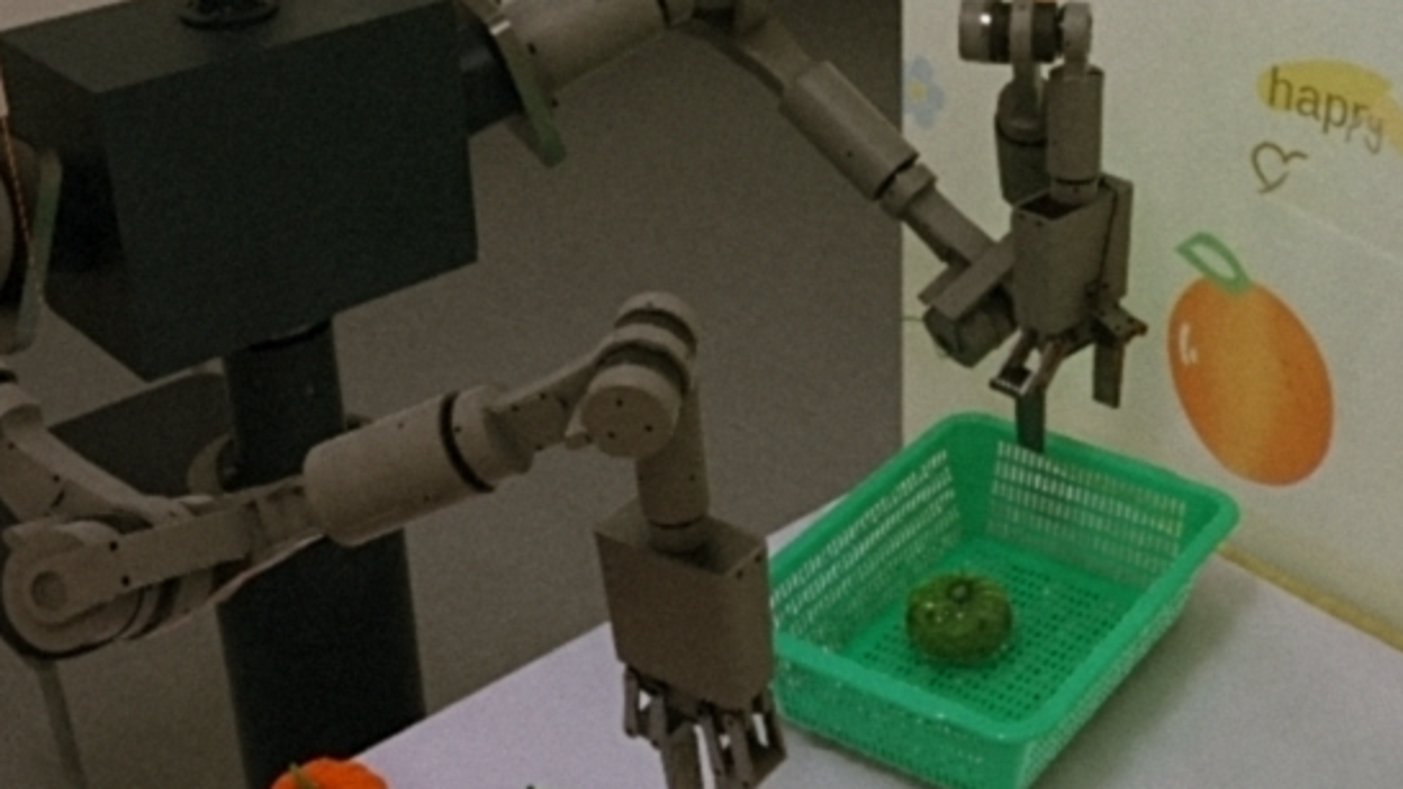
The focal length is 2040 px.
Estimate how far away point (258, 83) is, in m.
1.397
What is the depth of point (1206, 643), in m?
1.585
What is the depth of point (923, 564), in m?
1.646
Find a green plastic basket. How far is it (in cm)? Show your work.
Position in the image: (972, 443)
Edges: (863, 480), (1107, 694)
Size in pixels = √((1107 - 863)² + (694 - 480)²) = 325 px
Real size ≈ 25.4 cm
Distance from the camera = focal length · real size / size in pixels = 2040 · 25.4 / 325 = 159.4 cm
